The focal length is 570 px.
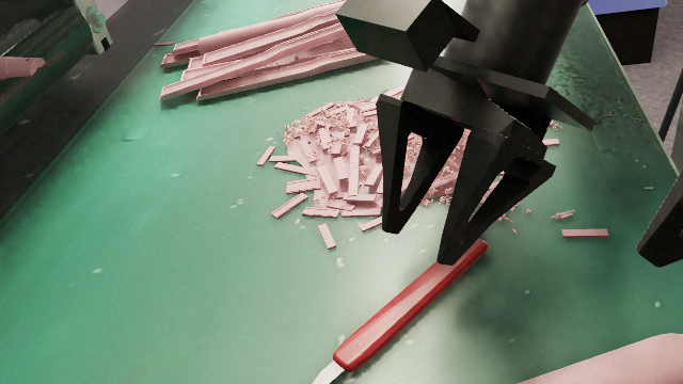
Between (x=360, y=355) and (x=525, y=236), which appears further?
(x=525, y=236)

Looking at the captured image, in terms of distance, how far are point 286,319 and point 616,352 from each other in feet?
0.585

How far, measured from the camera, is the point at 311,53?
627mm

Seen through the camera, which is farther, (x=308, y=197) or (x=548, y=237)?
(x=308, y=197)

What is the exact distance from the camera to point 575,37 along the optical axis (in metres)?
0.556

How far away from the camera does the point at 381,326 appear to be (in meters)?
0.316

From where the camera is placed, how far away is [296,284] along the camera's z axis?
365 millimetres

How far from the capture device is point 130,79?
0.676 metres

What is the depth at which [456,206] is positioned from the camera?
0.295 meters

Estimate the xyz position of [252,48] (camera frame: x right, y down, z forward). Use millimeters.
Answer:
(-98, -158, 631)

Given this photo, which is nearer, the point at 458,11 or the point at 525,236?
the point at 525,236

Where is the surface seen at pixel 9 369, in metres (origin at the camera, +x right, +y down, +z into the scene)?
(-0.204, 0.109, 0.353)

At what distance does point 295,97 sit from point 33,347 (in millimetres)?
315

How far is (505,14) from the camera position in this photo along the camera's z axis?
285mm

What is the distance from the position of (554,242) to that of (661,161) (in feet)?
0.361

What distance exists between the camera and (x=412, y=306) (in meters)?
0.324

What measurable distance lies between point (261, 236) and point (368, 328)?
12.4cm
